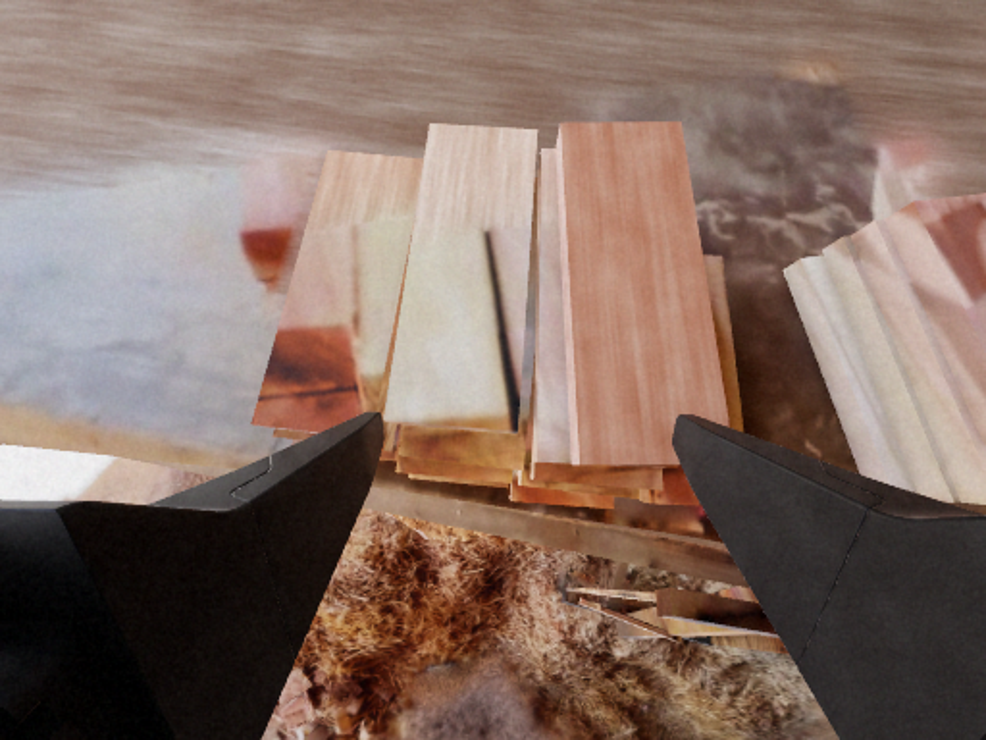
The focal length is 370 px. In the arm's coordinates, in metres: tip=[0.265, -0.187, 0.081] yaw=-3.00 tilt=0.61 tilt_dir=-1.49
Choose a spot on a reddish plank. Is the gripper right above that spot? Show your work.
Reddish plank: at (622, 343)
Where the gripper would land: (503, 445)
Gap right in the picture ≈ 0.056 m
Gap up in the picture ≈ 0.049 m
Picture right, in the arm's axes = (cos(yaw), sin(yaw)) = (cos(-3.00), sin(-3.00)) = (-0.990, -0.141)
Picture up, in the arm's axes = (-sin(yaw), cos(yaw)) = (0.141, -0.990)
Move = gap right * picture right + gap up * picture up = 0.056 * (-0.990, -0.141) + 0.049 * (0.141, -0.990) = (-0.049, -0.056) m
Target = tip + move = (0.265, -0.187) + (-0.049, -0.056) = (0.216, -0.243) m
Distance to move = sqrt((-0.049)^2 + (-0.056)^2) = 0.074 m
Lined up (within 0.02 m)? 0.074 >= 0.02, so no
